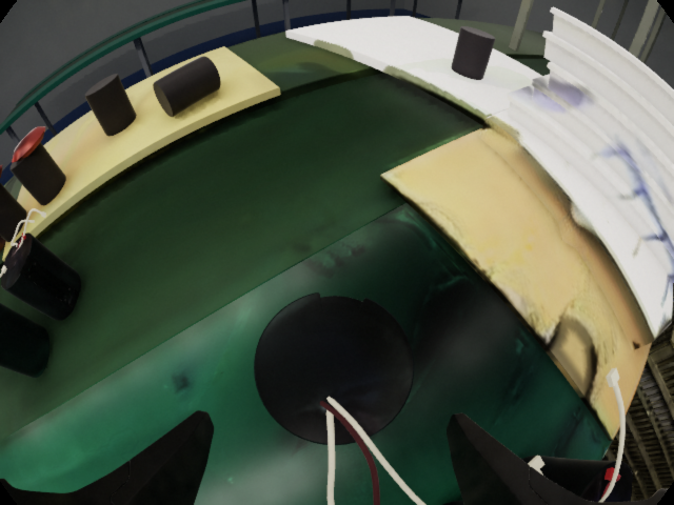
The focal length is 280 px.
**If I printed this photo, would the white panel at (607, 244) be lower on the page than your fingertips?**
No.

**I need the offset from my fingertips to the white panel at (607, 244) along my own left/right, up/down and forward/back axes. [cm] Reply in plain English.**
In the tool frame, the white panel at (607, 244) is offset from the fingertips by 32.0 cm to the right, 3.0 cm up and 15.3 cm forward.

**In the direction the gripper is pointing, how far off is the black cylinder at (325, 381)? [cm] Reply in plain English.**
Measured along the approach axis, the fingertips are short of the black cylinder at (325, 381) by 3.4 cm.

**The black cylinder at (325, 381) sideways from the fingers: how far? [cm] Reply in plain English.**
Laterally, the black cylinder at (325, 381) lies away from the gripper tips by 0.2 cm to the left.

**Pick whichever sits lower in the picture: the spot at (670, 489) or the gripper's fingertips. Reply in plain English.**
In the picture, the spot at (670, 489) appears lower than the gripper's fingertips.

